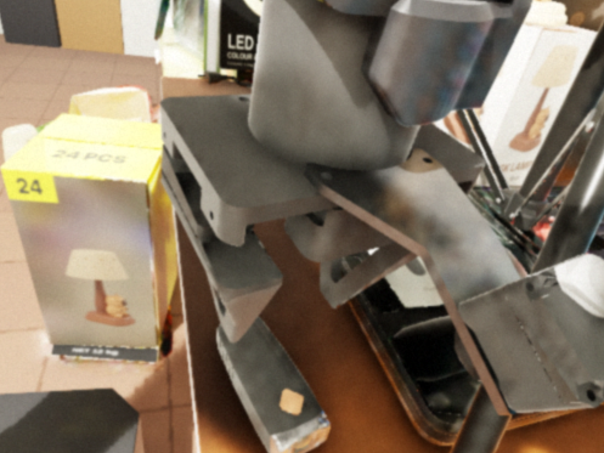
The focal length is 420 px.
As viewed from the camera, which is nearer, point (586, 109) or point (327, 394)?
point (327, 394)

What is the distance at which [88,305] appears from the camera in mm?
1129

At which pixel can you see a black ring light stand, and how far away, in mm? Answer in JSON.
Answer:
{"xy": [566, 131], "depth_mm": 333}

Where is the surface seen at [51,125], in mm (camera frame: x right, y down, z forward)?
(-658, -265, 1084)

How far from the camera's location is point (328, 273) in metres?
0.22

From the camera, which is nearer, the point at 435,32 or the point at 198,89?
the point at 435,32

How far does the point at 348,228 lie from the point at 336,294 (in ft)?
0.29

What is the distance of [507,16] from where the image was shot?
0.11 m

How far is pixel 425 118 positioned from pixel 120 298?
45.78 inches

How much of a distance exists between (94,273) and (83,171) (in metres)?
0.29

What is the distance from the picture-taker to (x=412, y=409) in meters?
0.23

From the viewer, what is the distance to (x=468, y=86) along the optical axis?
0.406 feet

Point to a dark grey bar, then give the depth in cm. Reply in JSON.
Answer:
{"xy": [269, 389], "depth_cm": 21.0}

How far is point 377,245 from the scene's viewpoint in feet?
0.48

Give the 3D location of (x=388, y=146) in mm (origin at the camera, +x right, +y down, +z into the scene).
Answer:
(25, -23, 123)

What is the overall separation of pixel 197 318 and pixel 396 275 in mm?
149

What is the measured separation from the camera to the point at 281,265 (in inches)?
13.25

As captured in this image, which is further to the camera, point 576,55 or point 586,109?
point 576,55

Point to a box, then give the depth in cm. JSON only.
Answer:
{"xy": [62, 194], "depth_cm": 93.5}

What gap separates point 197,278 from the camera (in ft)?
1.01
